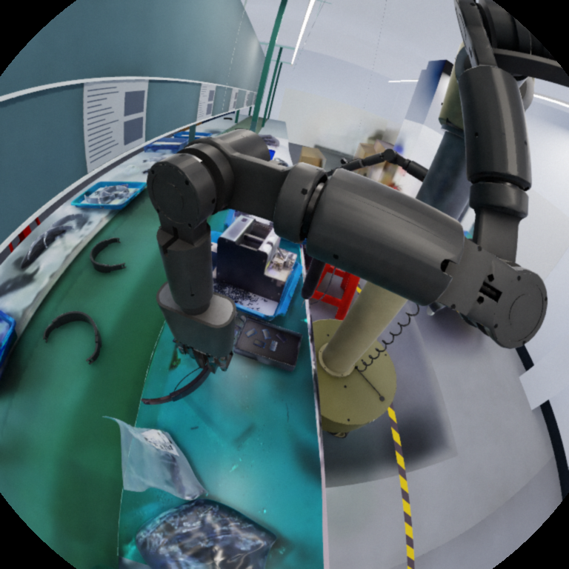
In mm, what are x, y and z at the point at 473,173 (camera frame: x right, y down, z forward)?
(174, -102, 159)

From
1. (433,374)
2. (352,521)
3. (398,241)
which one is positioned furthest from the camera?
(433,374)

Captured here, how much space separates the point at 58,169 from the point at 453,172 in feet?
2.808

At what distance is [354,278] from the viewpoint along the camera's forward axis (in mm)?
1574

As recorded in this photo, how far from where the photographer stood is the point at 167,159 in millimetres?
133

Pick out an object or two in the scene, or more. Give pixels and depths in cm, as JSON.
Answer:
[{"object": "blue tray", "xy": [264, 311], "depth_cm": 65.0}, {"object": "dark grey tray", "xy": [243, 347], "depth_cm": 54.8}, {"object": "black headband", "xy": [198, 383], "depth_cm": 38.9}]

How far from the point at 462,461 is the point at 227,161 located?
204.3 cm

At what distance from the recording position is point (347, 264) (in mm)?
147

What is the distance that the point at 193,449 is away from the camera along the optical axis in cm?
36.8

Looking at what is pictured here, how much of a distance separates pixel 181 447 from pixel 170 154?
1848 millimetres

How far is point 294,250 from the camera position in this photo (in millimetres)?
906

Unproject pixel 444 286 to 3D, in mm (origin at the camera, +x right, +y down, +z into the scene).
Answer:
(94, 1, 122)

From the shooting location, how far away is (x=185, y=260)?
0.181 m

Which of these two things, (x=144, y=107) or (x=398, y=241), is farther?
(x=144, y=107)

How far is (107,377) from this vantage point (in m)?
0.413

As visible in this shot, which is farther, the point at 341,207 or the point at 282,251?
the point at 282,251

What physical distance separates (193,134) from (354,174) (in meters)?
1.872

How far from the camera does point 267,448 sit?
0.404 meters
